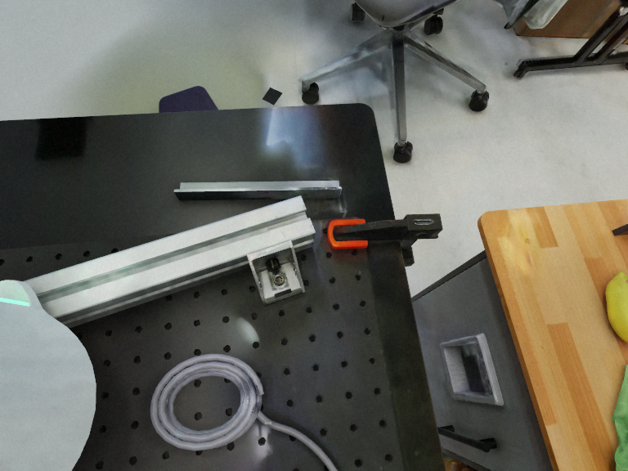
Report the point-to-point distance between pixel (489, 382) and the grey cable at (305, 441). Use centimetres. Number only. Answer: 40.3
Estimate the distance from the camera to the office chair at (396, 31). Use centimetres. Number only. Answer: 127.5
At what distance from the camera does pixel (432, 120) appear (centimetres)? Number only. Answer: 132.9
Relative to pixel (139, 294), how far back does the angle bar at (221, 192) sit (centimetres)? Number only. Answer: 6.5
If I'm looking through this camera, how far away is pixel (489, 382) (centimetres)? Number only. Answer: 57.4
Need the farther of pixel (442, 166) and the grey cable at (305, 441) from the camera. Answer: pixel (442, 166)
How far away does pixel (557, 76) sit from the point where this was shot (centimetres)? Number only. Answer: 144.5
